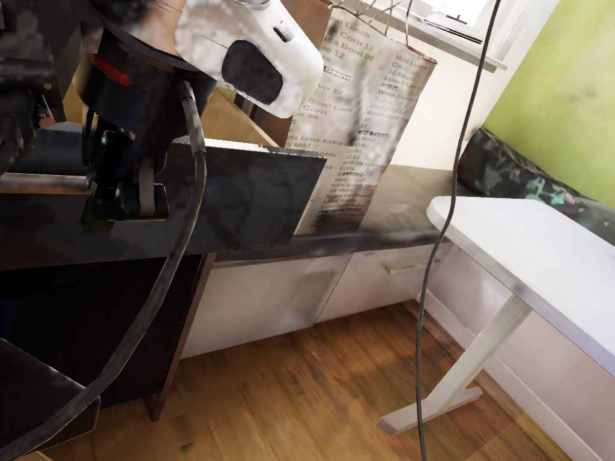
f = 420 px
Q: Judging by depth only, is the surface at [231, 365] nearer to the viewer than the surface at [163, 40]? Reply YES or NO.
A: NO
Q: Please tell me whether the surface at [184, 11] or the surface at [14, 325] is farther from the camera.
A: the surface at [14, 325]
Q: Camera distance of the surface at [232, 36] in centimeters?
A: about 19.5 centimeters
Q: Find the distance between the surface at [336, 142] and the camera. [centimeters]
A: about 100.7 centimeters
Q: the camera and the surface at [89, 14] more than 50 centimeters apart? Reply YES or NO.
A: NO
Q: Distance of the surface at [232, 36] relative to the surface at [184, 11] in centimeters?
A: about 2.3 centimeters
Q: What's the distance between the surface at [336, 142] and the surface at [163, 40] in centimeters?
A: about 83.1 centimeters
